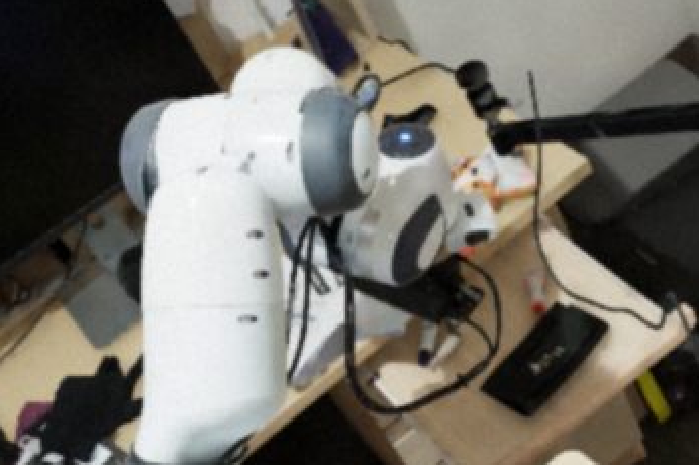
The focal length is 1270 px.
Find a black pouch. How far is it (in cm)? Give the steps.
Pixel: (566, 340)
Endpoints: (504, 404), (587, 311)
Span in the image = √((587 - 504)² + (404 - 311)²) = 125 px
Real span ≈ 16.6 cm
Depth = focal length × real span / span in the image = 1270 × 16.6 / 125 = 168.7 cm
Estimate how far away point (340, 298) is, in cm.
172.2
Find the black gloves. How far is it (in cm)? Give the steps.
Pixel: (89, 413)
Endpoints: (58, 385), (105, 438)
Span in the image = √((105 - 58)² + (438 - 385)²) = 71 px
Real span ≈ 9.9 cm
Depth = focal length × real span / span in the image = 1270 × 9.9 / 71 = 177.1 cm
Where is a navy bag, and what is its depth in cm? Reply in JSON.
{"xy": [320, 33], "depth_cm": 210.4}
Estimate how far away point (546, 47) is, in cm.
272.8
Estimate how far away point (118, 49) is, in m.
1.781
